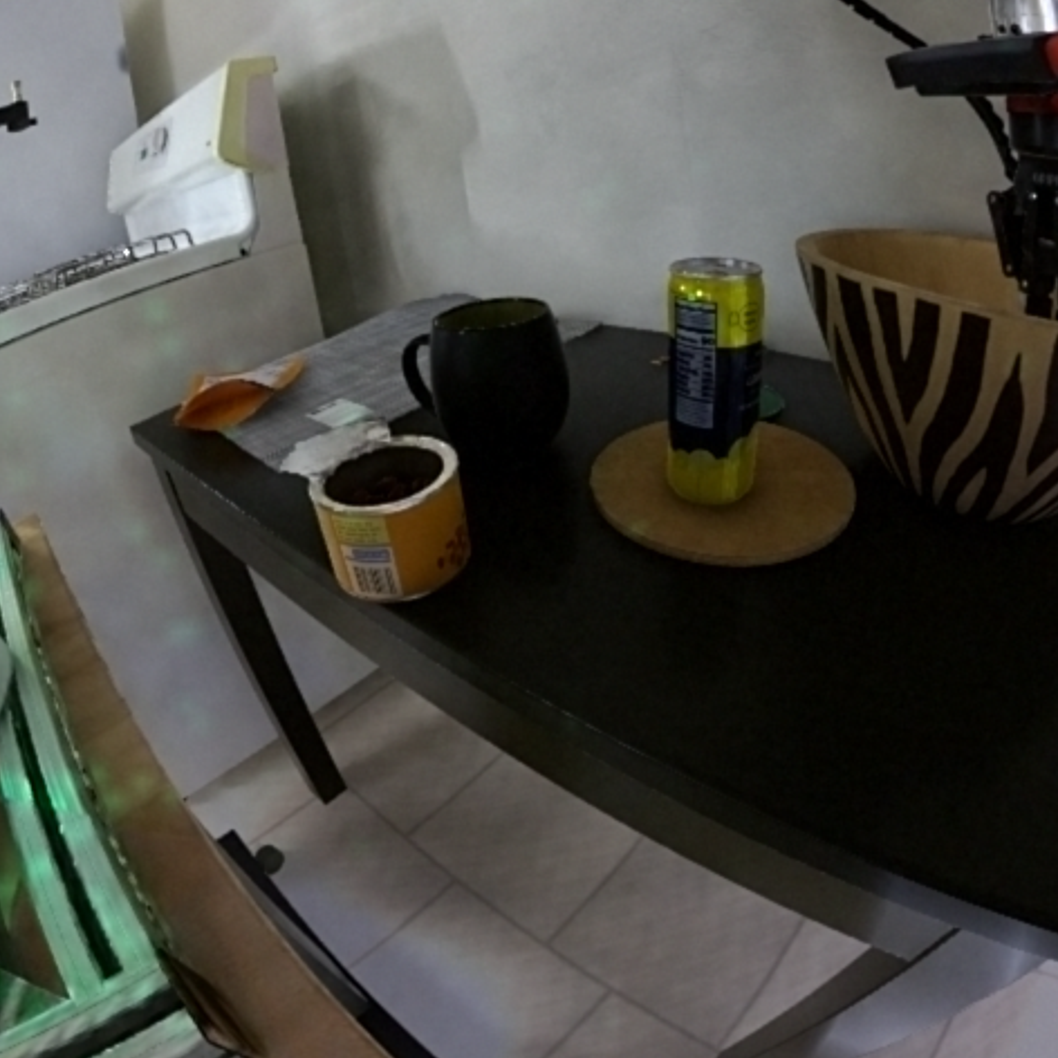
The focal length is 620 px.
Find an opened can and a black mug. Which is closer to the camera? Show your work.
Opened can: at (427, 545), depth ≈ 32.7 cm
Black mug: at (512, 413), depth ≈ 41.7 cm
Compare the depths: 32.7 < 41.7
Closer: opened can
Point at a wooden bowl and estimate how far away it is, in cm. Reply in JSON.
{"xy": [951, 415], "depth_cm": 25.7}
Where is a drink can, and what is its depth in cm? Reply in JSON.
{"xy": [729, 400], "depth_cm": 32.3}
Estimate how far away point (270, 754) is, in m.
1.09
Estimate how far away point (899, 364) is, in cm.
27.1
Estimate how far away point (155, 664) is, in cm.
89.0
